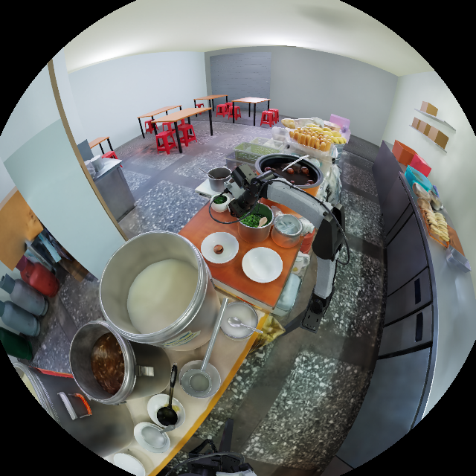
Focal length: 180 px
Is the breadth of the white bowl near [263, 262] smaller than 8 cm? no
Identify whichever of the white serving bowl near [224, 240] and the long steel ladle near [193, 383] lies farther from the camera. The white serving bowl is further.
